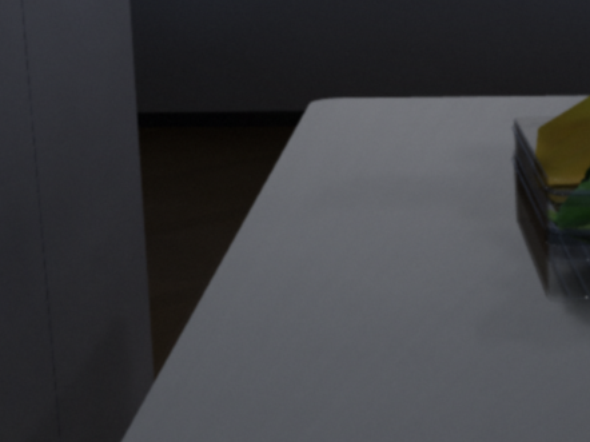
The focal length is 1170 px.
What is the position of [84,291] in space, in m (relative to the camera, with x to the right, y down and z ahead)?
(-0.236, 0.079, 1.311)

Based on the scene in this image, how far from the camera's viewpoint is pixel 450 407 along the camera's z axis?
557 mm

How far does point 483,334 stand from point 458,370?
2.05 inches

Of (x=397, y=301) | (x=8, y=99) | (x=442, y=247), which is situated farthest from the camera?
(x=8, y=99)

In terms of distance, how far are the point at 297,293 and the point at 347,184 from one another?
0.876 feet

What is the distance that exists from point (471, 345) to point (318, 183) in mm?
370

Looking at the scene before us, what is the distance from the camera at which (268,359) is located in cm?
62.0

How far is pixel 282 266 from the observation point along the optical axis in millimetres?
770

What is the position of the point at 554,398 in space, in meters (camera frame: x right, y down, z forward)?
(0.125, 0.085, 0.564)

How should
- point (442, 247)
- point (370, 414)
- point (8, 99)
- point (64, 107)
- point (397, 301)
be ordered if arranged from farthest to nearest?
point (64, 107) → point (8, 99) → point (442, 247) → point (397, 301) → point (370, 414)

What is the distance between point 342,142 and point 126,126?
1.437 ft

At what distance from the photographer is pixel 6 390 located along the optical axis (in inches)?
42.19

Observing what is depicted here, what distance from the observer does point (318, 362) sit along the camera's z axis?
0.615 meters

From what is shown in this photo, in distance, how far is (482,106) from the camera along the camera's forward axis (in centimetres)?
129.1

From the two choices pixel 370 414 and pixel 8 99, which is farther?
pixel 8 99

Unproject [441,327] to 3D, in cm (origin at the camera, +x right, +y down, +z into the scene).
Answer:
(8.2, 6.0, 65.7)

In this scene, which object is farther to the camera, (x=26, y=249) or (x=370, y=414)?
(x=26, y=249)

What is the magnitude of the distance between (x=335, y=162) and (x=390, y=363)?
461mm

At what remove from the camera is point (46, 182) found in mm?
1176

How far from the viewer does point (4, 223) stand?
1.064m

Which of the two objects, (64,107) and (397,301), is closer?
(397,301)

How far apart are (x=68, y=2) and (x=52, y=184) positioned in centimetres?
20.4

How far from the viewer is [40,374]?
116.6 centimetres
